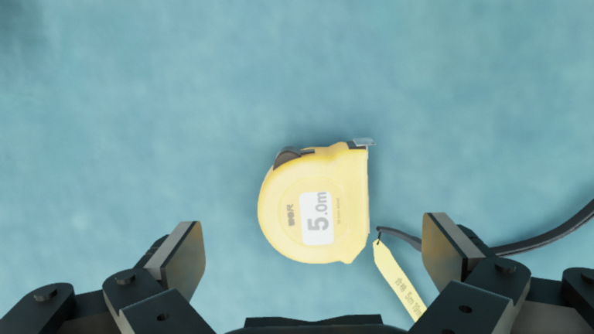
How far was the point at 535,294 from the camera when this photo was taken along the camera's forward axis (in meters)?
0.094

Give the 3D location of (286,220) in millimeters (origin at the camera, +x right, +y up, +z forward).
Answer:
(-6, -29, 202)

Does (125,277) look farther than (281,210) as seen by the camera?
No

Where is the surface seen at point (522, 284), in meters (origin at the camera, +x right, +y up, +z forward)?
(0.054, -0.028, 0.090)

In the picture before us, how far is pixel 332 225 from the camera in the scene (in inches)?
7.94

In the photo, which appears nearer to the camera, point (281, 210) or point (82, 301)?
point (82, 301)

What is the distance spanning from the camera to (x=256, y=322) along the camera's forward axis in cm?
8.5

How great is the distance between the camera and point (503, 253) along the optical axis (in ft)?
0.748

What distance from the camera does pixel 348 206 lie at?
0.650 ft

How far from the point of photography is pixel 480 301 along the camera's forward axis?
0.077 m

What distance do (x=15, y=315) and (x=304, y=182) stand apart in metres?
0.131

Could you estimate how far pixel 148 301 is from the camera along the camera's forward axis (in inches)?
3.27

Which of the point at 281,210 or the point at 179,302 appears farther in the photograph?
the point at 281,210

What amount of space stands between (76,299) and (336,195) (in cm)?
12.7

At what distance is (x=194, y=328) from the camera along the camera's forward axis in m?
0.074

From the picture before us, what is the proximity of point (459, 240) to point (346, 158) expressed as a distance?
0.085 m

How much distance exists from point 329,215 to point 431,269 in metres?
0.073
